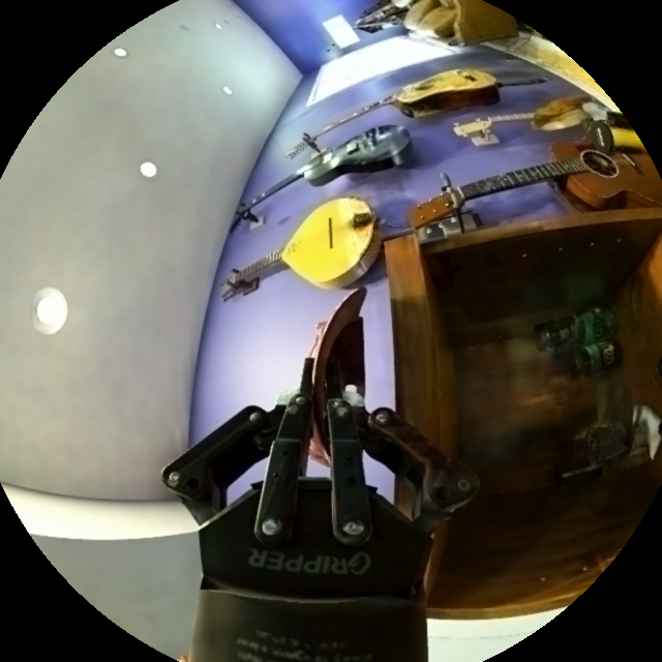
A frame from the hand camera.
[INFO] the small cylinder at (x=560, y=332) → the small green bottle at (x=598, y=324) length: 8.6 cm
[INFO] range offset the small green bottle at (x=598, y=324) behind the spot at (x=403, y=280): 3.8 cm
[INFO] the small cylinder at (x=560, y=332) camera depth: 29.1 cm
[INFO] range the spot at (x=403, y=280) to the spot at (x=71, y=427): 111.9 cm
